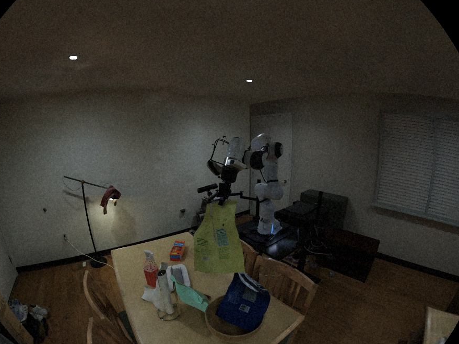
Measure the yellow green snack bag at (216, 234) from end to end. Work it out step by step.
True span ≈ 32.9 cm
Edge pixels: (213, 203), (220, 273)
Apparent span = √((220 - 213)² + (273 - 203)²) = 70 px
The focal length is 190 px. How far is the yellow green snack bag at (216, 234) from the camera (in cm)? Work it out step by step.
Distance from the camera = focal length · true span / apparent span = 190 · 32.9 / 70 = 89.3 cm
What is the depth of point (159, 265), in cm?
123.1
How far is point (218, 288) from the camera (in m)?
1.01
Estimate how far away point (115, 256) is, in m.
1.29
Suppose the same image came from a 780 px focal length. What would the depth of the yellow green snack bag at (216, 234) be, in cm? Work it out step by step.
Distance from the camera = focal length · true span / apparent span = 780 · 32.9 / 70 = 366.6 cm
